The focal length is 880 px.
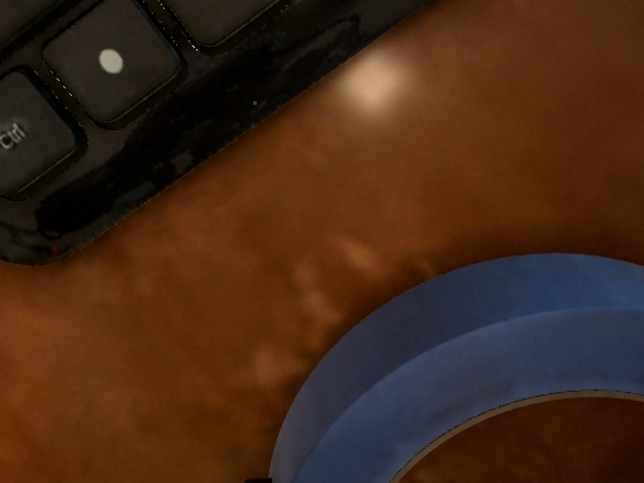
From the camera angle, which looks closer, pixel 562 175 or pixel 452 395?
pixel 452 395

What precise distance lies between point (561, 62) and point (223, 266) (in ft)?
0.264

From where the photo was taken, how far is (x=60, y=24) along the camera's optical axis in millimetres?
157

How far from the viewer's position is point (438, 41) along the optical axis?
17.5 centimetres

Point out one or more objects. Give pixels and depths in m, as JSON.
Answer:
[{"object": "blue tape roll", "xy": [434, 349], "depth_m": 0.142}]

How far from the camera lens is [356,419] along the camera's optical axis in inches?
5.70

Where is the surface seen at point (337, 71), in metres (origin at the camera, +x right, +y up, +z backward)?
(0.003, 0.034, -0.176)

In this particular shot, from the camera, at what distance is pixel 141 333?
0.624 feet

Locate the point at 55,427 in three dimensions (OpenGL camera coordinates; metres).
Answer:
(-0.060, -0.042, -0.196)

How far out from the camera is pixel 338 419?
0.145 meters

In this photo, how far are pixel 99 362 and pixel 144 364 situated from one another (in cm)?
1.0

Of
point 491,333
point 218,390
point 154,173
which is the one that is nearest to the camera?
point 491,333

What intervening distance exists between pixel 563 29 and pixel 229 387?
10.3 cm

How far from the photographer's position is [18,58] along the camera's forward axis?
0.159 meters

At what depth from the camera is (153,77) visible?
159 millimetres

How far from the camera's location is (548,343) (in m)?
0.142

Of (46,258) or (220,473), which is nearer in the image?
(46,258)

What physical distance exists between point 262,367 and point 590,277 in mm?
75
